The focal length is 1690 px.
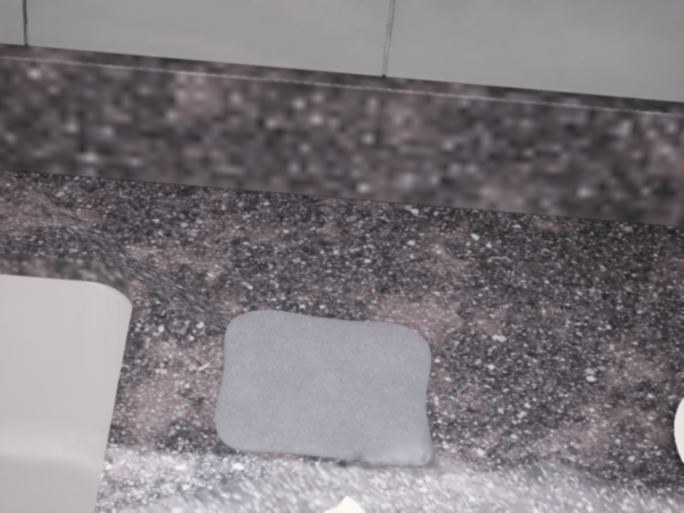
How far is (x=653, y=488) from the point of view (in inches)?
41.36

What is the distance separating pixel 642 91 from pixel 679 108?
0.029m

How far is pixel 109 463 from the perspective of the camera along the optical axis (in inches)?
40.53

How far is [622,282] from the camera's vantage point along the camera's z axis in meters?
1.195

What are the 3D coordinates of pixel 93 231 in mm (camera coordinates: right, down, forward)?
(-176, -18, 1190)

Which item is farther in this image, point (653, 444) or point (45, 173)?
point (45, 173)

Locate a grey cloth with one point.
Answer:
[299,364]

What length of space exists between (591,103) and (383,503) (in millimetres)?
336

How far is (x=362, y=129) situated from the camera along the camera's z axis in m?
1.196

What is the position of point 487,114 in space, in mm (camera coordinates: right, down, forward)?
(102, -100, 1184)

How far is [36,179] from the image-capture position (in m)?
1.228

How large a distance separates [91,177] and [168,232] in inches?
3.26

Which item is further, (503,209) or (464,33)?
(503,209)

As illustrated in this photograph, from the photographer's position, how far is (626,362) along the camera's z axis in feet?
3.719

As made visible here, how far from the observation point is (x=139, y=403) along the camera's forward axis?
106.9 cm

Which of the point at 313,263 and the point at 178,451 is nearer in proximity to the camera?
the point at 178,451

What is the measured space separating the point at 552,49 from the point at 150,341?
13.40 inches

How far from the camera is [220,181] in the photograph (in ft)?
4.038
